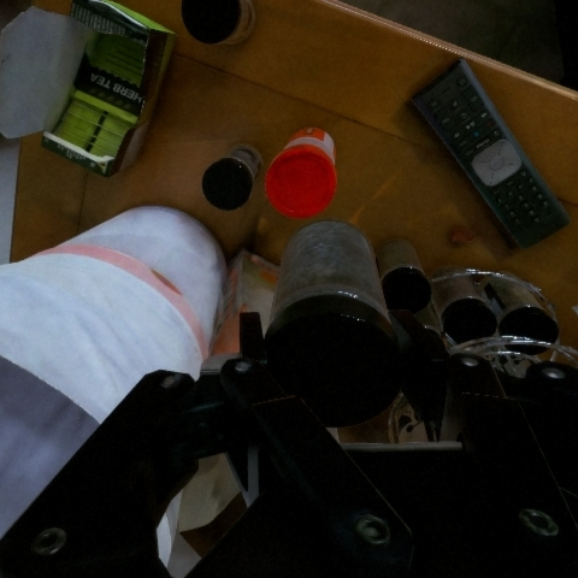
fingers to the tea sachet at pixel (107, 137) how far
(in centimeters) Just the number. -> 36.0
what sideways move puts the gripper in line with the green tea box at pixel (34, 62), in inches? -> left by 7.2
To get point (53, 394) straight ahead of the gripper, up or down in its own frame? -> down
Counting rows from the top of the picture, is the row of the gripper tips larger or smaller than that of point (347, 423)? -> Smaller
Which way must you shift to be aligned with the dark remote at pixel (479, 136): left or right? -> right
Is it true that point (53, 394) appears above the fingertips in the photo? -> Nope
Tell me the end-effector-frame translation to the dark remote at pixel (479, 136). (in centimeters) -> right by 18.8, up by 5.7, forward by 28.0
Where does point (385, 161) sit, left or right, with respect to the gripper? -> right
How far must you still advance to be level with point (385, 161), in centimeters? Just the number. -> 32.3
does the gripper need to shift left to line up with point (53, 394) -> Yep
